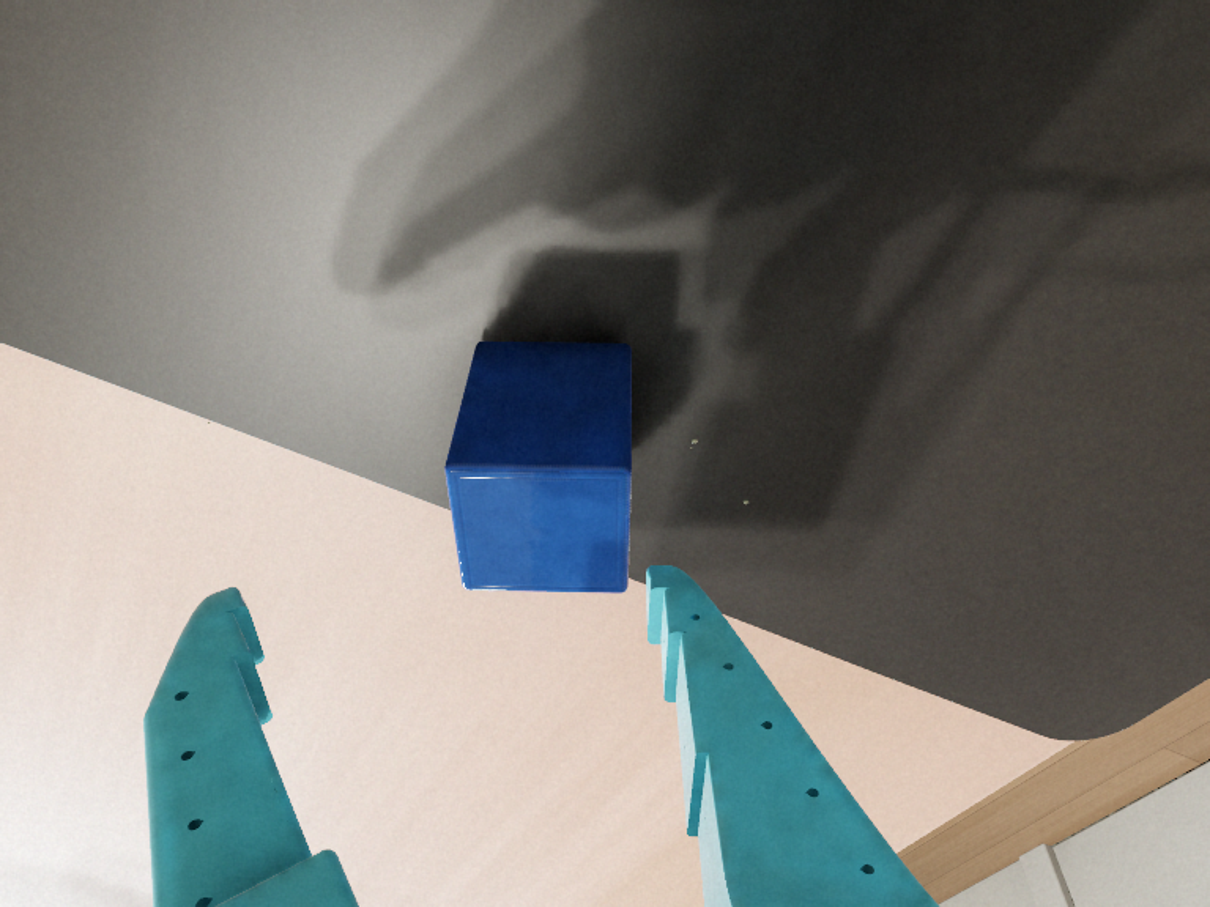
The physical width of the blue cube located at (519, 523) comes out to 0.028 metres.
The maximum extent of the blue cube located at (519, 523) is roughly 0.044 metres.
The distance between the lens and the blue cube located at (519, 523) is 0.140 metres.
